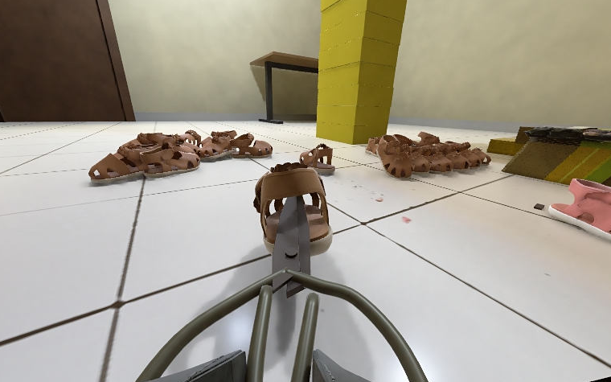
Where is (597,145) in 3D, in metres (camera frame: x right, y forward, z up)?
(0.684, 0.515, 0.105)

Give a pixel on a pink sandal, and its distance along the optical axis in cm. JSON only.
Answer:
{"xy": [587, 207], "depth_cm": 33.6}

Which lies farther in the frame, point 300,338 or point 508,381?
point 508,381

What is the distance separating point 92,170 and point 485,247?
0.743m

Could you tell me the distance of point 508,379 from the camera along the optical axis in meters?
0.148

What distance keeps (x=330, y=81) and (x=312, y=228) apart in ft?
4.064

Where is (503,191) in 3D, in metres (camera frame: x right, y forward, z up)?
(0.462, 0.513, 0.000)

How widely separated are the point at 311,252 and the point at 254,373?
0.084 m

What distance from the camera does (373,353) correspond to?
0.532 feet

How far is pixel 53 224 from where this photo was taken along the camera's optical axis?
32.5 centimetres

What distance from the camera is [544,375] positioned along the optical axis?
5.93 inches

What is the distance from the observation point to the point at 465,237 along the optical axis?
0.316m

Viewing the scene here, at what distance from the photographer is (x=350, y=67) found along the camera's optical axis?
108.8 cm

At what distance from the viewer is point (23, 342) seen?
0.540 ft

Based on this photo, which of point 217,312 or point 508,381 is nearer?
point 217,312

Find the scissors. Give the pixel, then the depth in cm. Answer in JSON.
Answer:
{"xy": [294, 220], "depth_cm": 16.9}

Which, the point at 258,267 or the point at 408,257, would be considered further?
the point at 408,257

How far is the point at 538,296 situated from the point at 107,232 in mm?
517

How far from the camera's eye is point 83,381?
5.59 inches
